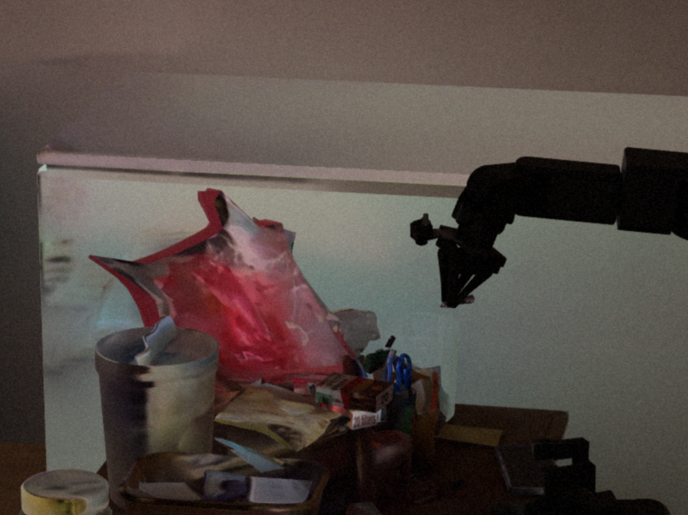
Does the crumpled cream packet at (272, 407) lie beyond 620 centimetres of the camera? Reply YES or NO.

NO

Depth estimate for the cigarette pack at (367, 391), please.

Roughly 376 centimetres from the viewpoint.

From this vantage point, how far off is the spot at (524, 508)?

It's roughly 338 centimetres from the lens.

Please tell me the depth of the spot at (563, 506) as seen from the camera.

It's 337 centimetres away.

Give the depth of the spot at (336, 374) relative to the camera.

It's 382 centimetres away.

